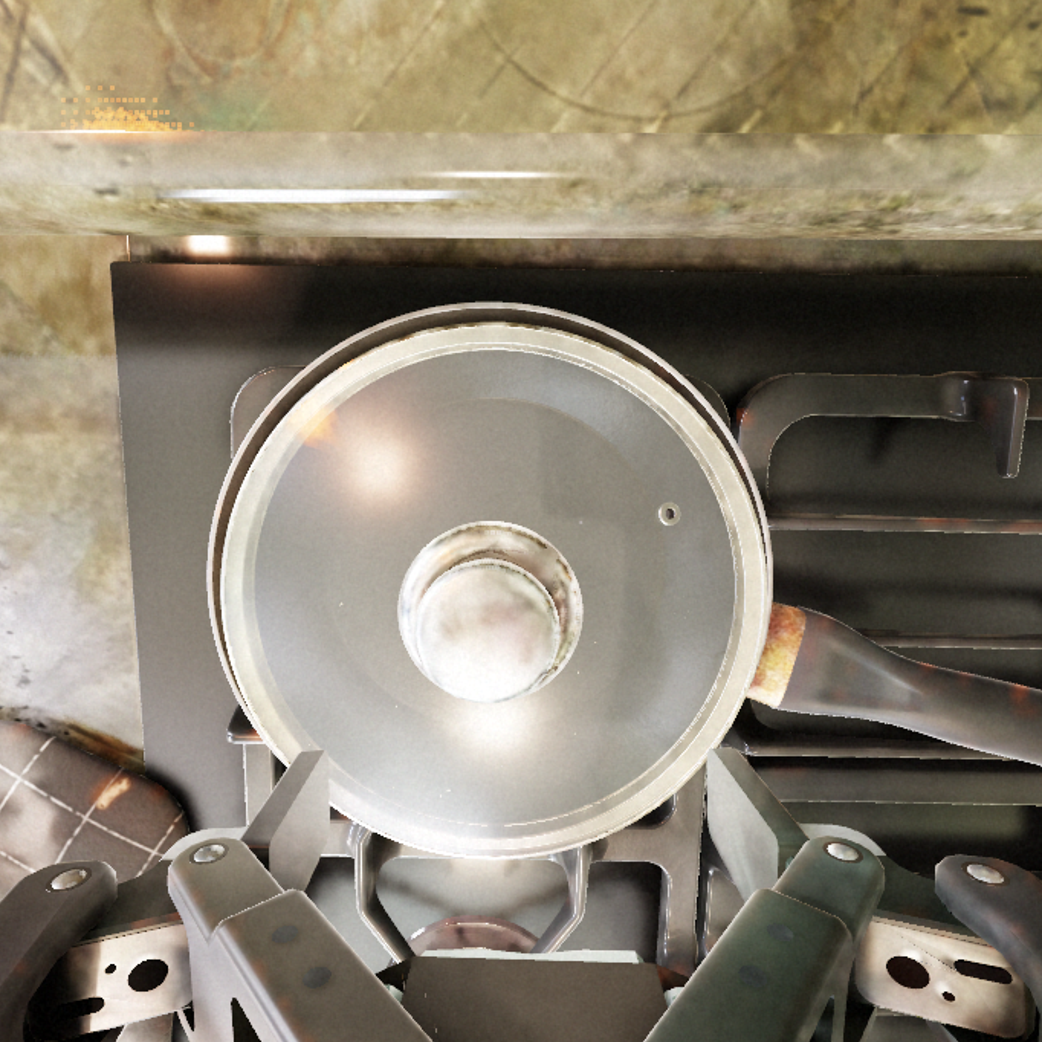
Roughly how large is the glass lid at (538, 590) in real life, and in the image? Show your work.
Physical size ≈ 19.1 cm
Opposite edges: (220, 590), (766, 590)
Size in pixels = 766 - 220 = 546 px
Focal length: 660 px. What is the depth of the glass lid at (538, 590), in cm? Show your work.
Distance = focal length * physical size / size in pixels = 660 * 19.1 / 546 = 23.1 cm
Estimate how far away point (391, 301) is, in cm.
31.3
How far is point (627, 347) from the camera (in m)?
0.23
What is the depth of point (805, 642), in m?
0.24
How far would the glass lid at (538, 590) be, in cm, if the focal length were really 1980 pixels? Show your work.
Distance = focal length * physical size / size in pixels = 1980 * 19.1 / 546 = 69.3 cm
